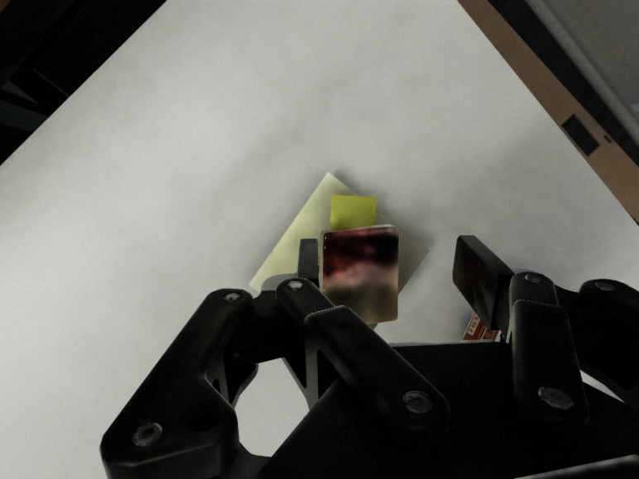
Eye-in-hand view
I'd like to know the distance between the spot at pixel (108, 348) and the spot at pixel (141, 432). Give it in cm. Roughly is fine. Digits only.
18
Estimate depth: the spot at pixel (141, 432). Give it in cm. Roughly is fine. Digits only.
7
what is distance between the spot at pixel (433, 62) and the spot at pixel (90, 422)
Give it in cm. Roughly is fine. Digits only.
29
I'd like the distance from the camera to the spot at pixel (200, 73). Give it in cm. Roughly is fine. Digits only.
22
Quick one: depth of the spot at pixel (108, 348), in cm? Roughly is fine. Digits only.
23
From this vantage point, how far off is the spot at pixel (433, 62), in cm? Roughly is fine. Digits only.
24
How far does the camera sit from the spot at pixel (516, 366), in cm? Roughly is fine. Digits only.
8
